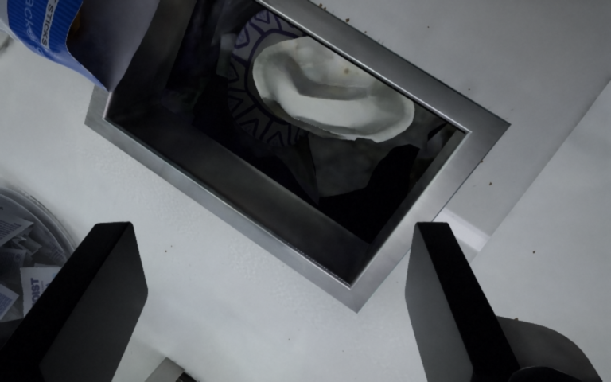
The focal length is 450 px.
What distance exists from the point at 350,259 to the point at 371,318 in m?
0.055

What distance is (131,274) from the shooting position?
9.3cm

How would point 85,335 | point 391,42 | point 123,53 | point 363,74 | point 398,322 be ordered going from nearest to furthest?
point 85,335, point 391,42, point 123,53, point 398,322, point 363,74

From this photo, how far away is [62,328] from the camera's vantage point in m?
0.067

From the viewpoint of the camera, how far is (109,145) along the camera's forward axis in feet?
1.303

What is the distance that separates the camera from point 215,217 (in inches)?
15.15

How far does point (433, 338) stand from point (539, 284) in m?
0.269

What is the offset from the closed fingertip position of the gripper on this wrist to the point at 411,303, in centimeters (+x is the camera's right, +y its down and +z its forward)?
(3.0, 1.1, -0.7)

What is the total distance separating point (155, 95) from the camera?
1.440 ft

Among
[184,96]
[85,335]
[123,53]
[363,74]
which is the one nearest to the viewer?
[85,335]

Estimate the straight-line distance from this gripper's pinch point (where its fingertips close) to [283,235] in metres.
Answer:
0.276

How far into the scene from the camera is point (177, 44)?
0.419 metres

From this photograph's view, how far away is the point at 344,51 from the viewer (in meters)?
0.298

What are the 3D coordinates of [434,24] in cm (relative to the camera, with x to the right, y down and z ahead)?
(8.0, -10.3, 27.6)

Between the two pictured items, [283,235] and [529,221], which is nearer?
[529,221]

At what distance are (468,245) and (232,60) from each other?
14.07 inches

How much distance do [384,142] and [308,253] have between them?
19.7 centimetres

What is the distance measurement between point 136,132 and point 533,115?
315 mm

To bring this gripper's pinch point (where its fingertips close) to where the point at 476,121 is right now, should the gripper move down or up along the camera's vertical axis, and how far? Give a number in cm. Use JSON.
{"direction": "up", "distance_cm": 5.7}

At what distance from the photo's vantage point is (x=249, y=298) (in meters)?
0.403

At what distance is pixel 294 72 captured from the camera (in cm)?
47.0

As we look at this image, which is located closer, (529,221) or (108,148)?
(529,221)

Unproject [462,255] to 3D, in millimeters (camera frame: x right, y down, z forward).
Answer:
(29, 12, 83)

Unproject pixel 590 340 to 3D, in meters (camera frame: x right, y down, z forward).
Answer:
(0.197, 0.103, 0.308)

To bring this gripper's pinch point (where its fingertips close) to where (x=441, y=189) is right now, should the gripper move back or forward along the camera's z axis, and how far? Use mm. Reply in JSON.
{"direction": "forward", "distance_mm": 205}

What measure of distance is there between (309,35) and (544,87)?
0.152 meters

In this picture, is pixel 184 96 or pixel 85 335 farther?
pixel 184 96
